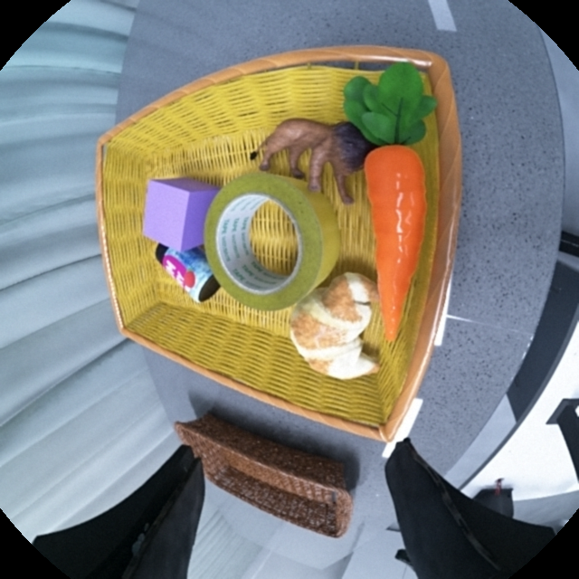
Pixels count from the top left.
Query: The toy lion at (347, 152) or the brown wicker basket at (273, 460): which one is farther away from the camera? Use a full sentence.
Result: In terms of distance to the camera, between the toy lion at (347, 152) and the brown wicker basket at (273, 460) the larger belongs to the brown wicker basket.
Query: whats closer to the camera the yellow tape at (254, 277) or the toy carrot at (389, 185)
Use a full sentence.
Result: Depth-wise, of the yellow tape at (254, 277) and the toy carrot at (389, 185), the nearer is the toy carrot.
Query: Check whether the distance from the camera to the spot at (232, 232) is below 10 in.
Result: Yes.
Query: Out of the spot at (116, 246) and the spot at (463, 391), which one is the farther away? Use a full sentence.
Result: For the spot at (116, 246) versus the spot at (463, 391), the deeper object is the spot at (116, 246).
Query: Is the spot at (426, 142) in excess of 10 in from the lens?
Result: No.
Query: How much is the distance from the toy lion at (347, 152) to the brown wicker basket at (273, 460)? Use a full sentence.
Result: The direct distance between the toy lion at (347, 152) and the brown wicker basket at (273, 460) works out to 14.5 in.
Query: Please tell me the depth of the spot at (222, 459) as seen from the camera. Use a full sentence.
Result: The spot at (222, 459) appears at a camera distance of 17.3 in.
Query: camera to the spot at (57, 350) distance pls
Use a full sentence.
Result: The spot at (57, 350) appears at a camera distance of 11.5 in.
